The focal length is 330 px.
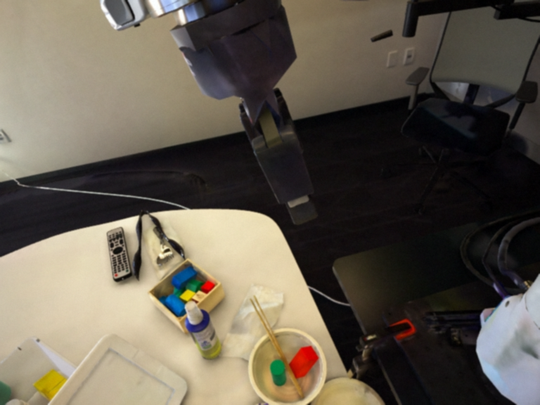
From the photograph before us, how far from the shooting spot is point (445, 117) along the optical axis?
187.4cm

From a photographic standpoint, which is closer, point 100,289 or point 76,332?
point 76,332

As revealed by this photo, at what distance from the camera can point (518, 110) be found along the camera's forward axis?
1670mm

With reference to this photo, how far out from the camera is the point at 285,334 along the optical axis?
0.71 m

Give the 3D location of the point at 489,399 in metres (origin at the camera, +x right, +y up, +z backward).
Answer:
(0.330, -0.297, -0.497)

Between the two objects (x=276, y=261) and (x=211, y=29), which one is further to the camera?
(x=276, y=261)

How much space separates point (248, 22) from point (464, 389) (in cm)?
59.6

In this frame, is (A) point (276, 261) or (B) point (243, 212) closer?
(A) point (276, 261)

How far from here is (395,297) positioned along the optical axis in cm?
64.9

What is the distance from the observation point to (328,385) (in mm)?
659

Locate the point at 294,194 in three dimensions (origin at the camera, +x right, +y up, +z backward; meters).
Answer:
(0.018, 0.006, -0.235)

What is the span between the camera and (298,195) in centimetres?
23.7

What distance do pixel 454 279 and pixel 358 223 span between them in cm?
134.9

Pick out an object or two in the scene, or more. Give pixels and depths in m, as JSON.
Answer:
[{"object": "yellow block", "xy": [48, 379], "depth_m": 0.703}, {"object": "red block", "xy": [300, 361], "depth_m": 0.663}, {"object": "green cylinder block", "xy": [280, 371], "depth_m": 0.643}, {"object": "spray bottle", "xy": [208, 342], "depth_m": 0.680}, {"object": "chair", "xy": [481, 122], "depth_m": 1.798}]

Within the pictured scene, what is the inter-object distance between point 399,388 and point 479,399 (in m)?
0.11

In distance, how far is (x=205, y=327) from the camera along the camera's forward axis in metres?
0.65

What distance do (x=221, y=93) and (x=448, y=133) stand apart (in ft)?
6.08

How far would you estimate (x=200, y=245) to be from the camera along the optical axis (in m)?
0.99
